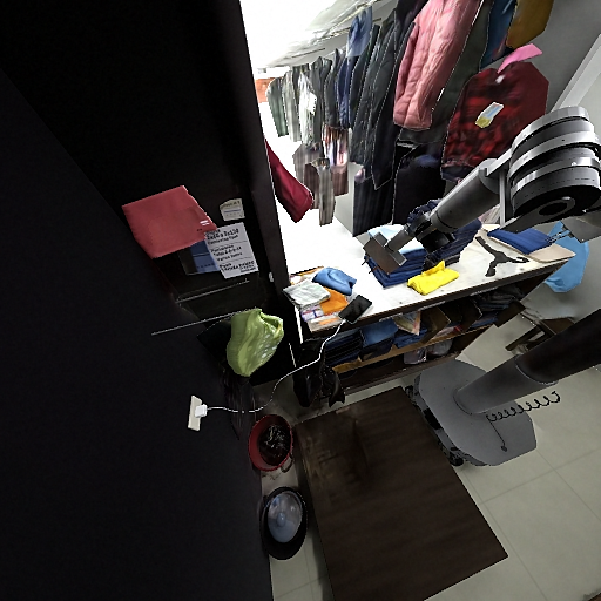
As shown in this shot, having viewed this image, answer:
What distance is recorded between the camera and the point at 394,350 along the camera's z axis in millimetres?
1258

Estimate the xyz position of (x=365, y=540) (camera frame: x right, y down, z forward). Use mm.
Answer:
(370, 1365, 1059)

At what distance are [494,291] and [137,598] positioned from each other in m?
1.735

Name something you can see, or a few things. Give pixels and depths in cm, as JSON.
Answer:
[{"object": "round container", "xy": [279, 508], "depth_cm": 109.4}, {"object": "orange cloth", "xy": [330, 305], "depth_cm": 84.1}, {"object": "dark brown rectangular slab", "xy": [397, 537], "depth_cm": 105.9}, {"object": "green plastic bag", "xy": [258, 339], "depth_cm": 75.3}, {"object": "blue folded jeans", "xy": [326, 278], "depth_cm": 91.6}]

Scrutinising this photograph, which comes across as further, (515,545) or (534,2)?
(515,545)

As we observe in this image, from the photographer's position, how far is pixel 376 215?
2.411 meters

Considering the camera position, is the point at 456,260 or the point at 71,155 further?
the point at 456,260

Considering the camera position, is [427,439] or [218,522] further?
[427,439]

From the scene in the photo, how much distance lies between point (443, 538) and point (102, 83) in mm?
2315

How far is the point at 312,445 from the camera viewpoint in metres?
1.367

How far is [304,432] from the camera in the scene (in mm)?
1424

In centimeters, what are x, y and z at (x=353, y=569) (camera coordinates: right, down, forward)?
(28.6, 144.2, 99.7)

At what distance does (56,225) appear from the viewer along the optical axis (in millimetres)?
423

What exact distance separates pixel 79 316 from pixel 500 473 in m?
2.427

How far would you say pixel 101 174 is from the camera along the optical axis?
21.37 inches

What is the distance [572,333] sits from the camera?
71.8 cm

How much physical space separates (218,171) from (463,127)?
1547mm

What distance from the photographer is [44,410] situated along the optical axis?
324 mm
